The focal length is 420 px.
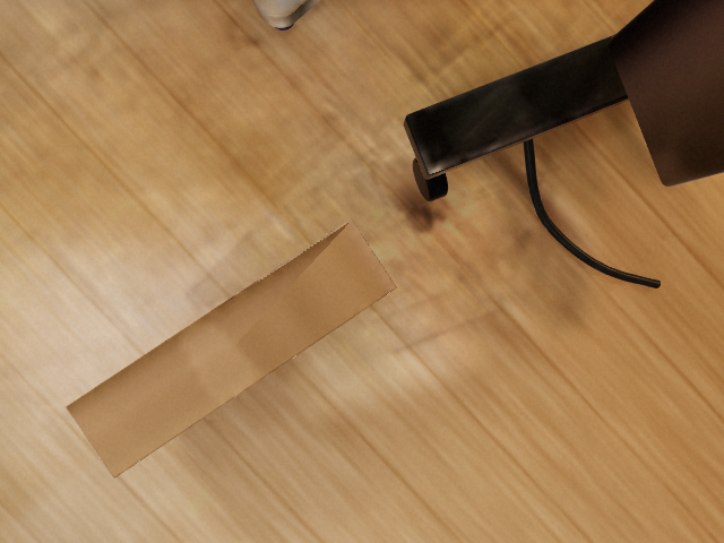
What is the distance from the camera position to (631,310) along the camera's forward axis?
608 mm

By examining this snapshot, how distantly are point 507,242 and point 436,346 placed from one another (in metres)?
0.182

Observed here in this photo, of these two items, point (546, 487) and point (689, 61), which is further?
point (546, 487)

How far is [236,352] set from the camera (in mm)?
438

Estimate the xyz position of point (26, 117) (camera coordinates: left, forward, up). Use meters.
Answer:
(0.463, 0.573, 0.213)

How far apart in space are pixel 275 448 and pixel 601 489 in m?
0.473

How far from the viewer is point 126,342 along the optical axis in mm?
574

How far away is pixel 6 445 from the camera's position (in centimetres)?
56.5

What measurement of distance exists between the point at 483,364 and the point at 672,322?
288 millimetres

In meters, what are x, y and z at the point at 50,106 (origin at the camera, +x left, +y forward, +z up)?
(0.431, 0.575, 0.228)

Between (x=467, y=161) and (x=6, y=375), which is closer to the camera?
(x=467, y=161)

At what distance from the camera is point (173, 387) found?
0.434 meters

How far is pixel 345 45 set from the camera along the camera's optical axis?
23.43 inches

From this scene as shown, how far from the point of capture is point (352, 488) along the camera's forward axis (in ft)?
1.920

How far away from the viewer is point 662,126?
449 mm

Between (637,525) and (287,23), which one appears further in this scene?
(637,525)

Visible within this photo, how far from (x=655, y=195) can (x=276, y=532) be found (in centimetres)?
73.0
